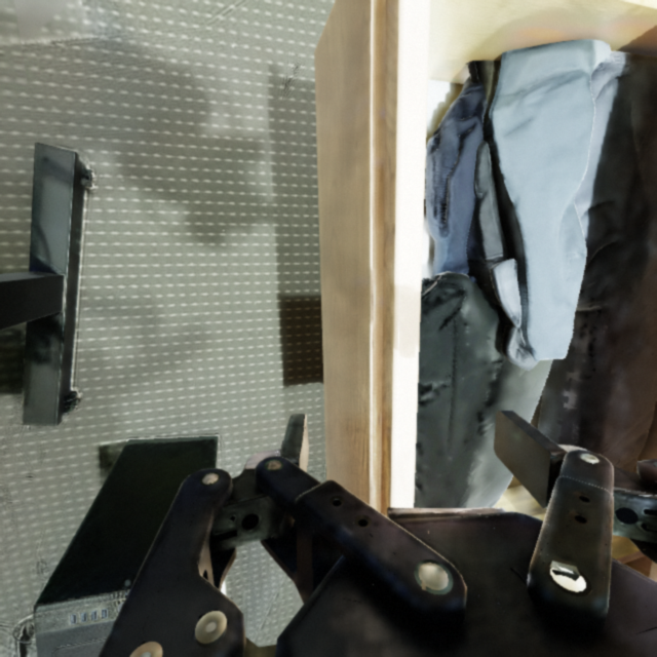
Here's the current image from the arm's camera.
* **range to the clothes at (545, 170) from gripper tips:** 30 cm
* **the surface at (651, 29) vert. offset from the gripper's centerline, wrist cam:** 28 cm up
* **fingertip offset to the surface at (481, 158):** 12 cm to the right, 17 cm up, 21 cm forward
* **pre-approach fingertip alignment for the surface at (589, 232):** 26 cm to the right, 10 cm up
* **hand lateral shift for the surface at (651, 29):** 26 cm to the right
